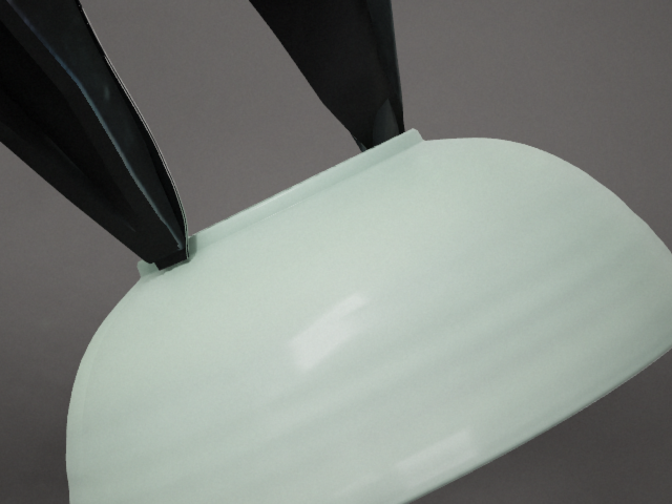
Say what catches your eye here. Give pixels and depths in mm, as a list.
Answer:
- green bowl (197, 373): 424 mm

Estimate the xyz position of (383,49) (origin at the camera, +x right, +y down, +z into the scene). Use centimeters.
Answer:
(1.0, -4.2, 49.0)

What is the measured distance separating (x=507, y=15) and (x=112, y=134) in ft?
1.759

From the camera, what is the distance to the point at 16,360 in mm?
715

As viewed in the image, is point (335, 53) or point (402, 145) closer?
point (402, 145)

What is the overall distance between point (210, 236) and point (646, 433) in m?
0.299

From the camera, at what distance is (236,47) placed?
90.7 centimetres

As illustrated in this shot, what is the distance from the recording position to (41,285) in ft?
2.466

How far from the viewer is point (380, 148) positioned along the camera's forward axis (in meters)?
0.452

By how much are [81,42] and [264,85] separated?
0.451 meters

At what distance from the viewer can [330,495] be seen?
41.0cm

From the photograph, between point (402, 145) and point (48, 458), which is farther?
point (48, 458)

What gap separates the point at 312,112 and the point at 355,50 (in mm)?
377

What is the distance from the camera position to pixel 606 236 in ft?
1.446

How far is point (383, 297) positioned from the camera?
0.417 meters

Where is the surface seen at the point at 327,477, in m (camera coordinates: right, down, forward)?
(-0.002, 0.039, 0.410)

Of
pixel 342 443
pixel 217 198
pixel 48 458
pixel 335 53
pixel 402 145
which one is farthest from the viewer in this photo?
pixel 217 198

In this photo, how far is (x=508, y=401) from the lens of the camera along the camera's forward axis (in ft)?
1.353
